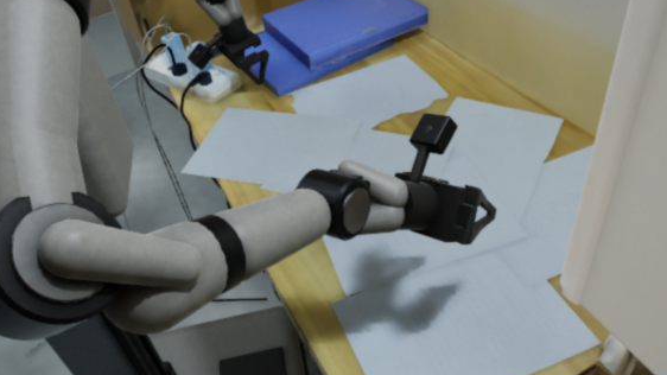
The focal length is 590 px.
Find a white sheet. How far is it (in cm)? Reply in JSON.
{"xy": [271, 151], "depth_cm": 112.1}
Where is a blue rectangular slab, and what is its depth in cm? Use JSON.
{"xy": [347, 14], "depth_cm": 136.8}
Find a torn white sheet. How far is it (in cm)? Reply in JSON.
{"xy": [402, 77], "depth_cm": 126.3}
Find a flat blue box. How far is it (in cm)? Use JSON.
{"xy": [277, 77], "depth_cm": 127.2}
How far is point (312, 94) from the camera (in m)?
1.251
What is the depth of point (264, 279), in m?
1.790
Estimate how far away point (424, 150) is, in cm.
67.8
